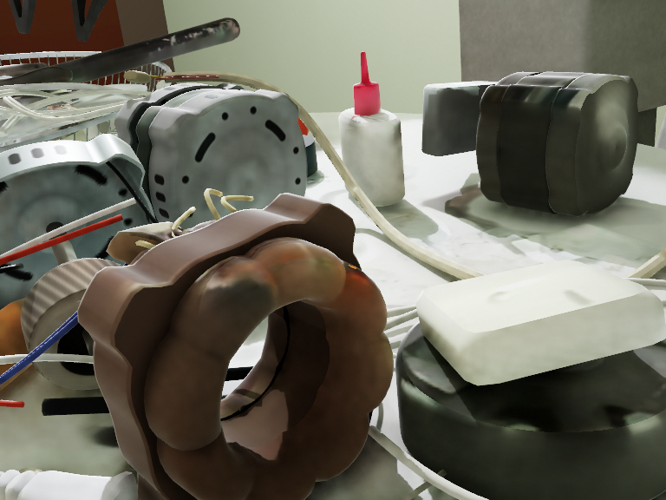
**Question:** What depth would a depth sensor at the camera report for point column 495, row 104? Reply in plain English.
**Answer:** In this image, the depth of point column 495, row 104 is roughly 390mm.

**Question:** Which sits further from the lens, the white rectangular block at column 604, row 312 or the dark motor at column 574, row 144? Reply in plain English.
**Answer:** In terms of distance to the camera, between the dark motor at column 574, row 144 and the white rectangular block at column 604, row 312 the larger belongs to the dark motor.

**Question:** What's farther from the viewpoint: the brown stator at column 292, row 444 or the beige cable at column 444, row 261? Reply in plain English.
**Answer:** Comparing how far the brown stator at column 292, row 444 and the beige cable at column 444, row 261 are from the camera, the farther is the beige cable.

**Question:** How far is point column 228, row 402 from me, looking through this camera? Reply in plain English.
**Answer:** In this image, the depth of point column 228, row 402 is roughly 222mm.

